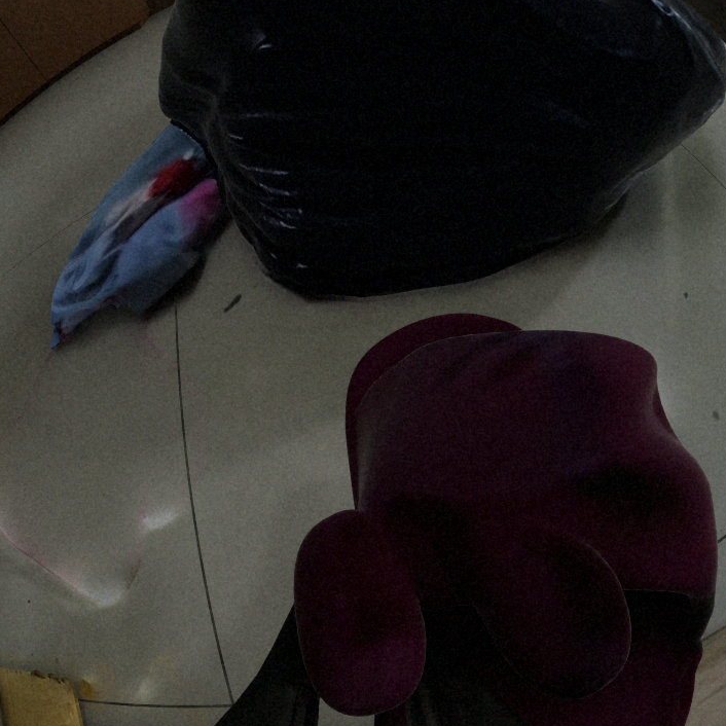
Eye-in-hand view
nearest pick (the black rubbish bag at 392,95, the blue cloth at 171,219): black rubbish bag
range to pixel 679,559 (mm): 53
shallower of pixel 88,571 and pixel 111,240: pixel 88,571
measured depth of pixel 265,494 (mm): 253
pixel 368,186 distance from lens (mm): 227
farthest of pixel 722,534 and pixel 53,317: pixel 53,317
spatial distance the blue cloth at 171,219 to pixel 679,559 (mm): 405
